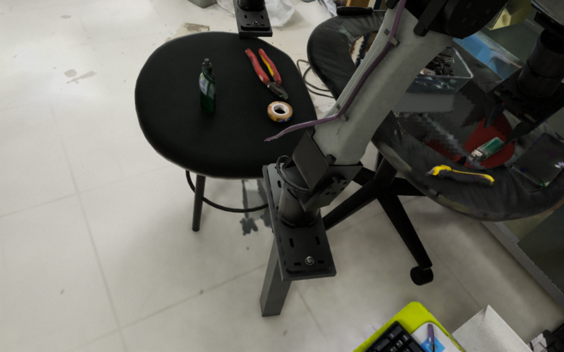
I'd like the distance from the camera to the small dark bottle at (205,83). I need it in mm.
743 mm
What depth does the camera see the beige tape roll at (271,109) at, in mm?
806 mm
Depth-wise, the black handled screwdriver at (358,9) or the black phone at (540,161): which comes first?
the black phone
